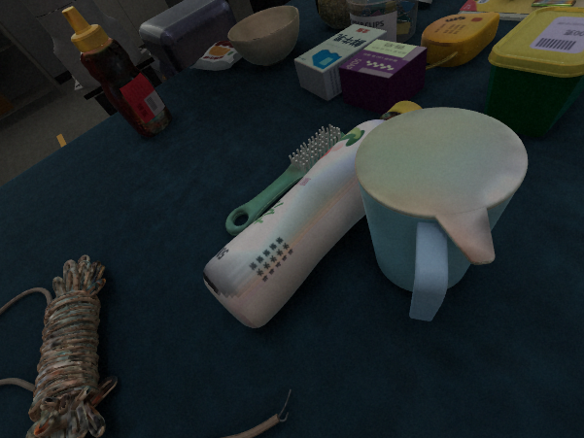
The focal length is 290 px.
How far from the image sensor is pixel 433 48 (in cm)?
33.8

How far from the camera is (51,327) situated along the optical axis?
0.229m

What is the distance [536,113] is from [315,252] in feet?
0.716

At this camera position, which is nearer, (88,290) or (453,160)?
(453,160)

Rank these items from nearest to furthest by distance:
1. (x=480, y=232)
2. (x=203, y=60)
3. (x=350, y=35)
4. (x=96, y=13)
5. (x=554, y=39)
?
(x=480, y=232) < (x=554, y=39) < (x=350, y=35) < (x=203, y=60) < (x=96, y=13)

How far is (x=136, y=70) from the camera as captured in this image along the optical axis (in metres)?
0.393

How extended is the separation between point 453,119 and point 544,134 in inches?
6.68

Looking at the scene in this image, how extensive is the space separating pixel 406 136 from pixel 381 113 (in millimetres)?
195

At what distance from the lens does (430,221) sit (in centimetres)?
12.5

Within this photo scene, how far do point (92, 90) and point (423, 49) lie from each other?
660mm

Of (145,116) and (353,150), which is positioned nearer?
(353,150)

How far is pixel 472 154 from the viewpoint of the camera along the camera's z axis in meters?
0.133

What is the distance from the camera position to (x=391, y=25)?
38.4cm

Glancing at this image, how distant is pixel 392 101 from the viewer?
310 mm

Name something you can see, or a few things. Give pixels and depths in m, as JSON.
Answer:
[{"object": "white snack packet", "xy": [211, 60], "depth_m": 0.511}, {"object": "green tub", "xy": [520, 100], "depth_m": 0.236}, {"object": "honey bottle", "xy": [117, 84], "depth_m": 0.379}, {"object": "white drink bottle", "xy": [326, 196], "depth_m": 0.206}, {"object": "light blue pitcher", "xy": [404, 237], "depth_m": 0.145}]

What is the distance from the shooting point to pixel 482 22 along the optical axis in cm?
32.6

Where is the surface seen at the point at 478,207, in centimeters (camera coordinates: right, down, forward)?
(7.7, -0.5, 11.7)

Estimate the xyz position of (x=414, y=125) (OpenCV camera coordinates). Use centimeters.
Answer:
(6.7, -5.1, 15.4)
